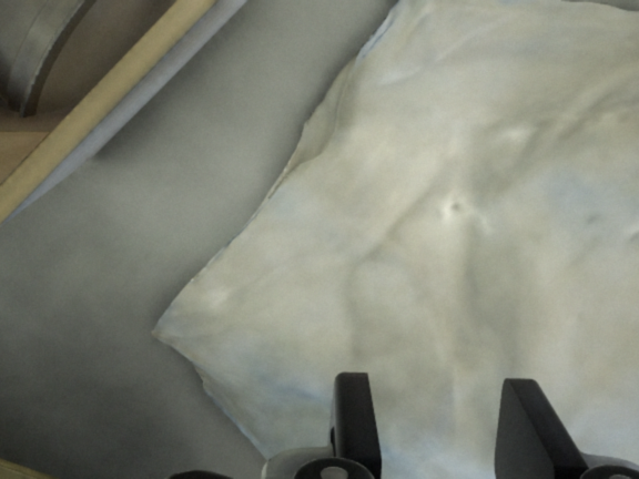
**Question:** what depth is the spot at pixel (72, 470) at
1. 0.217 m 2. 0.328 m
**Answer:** 1

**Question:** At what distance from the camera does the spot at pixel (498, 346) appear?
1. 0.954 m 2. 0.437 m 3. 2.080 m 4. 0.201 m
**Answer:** 4

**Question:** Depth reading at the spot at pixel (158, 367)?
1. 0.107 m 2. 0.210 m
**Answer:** 2

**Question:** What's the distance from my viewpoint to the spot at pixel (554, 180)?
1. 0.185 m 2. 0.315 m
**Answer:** 1

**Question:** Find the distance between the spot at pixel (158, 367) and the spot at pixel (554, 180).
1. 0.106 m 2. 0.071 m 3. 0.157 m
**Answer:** 1

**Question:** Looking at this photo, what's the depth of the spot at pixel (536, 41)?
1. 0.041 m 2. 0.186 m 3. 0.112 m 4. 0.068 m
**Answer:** 2

